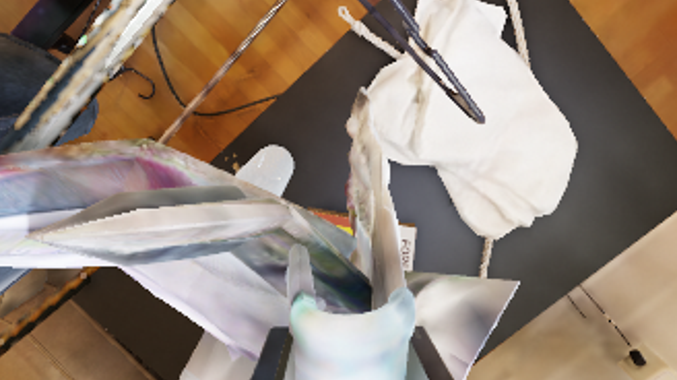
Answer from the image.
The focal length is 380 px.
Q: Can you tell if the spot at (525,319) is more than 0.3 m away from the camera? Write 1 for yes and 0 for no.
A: 1
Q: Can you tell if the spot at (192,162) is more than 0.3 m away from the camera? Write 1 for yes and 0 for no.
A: 0
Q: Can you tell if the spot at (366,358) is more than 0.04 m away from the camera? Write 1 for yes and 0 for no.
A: 1
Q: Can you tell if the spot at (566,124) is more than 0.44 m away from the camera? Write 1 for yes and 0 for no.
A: 1
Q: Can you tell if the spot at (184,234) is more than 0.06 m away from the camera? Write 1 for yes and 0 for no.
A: 1
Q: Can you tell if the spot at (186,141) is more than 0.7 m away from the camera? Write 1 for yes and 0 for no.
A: 1
